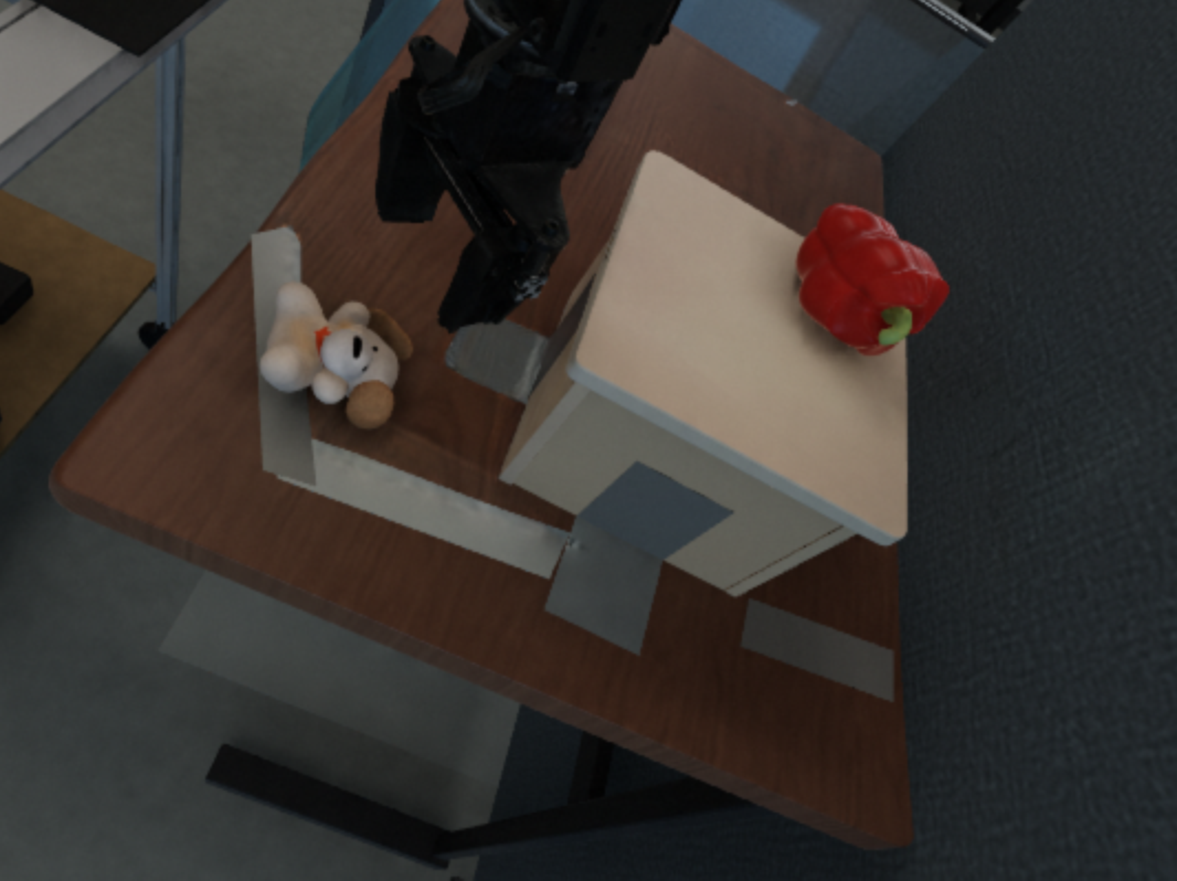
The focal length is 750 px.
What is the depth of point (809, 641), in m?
0.378
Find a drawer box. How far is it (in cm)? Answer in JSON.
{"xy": [672, 321], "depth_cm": 29.9}
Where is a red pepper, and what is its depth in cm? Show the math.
Pixel: (862, 283)
Endpoints: (806, 236), (922, 327)
Size in the image = √((922 − 806)² + (327 − 236)²) = 147 px
Actual size ≈ 6.3 cm
Distance from the camera = focal length × actual size ÷ size in the image = 750 × 6.3 ÷ 147 = 32.1 cm
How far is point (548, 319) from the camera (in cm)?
42.0
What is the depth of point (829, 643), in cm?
38.2
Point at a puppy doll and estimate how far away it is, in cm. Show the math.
Pixel: (338, 358)
Endpoints: (269, 334), (397, 378)
Size in the image = √((397 − 269)² + (378 − 334)²) = 135 px
Actual size ≈ 5.7 cm
Distance from the camera = focal length × actual size ÷ size in the image = 750 × 5.7 ÷ 135 = 31.7 cm
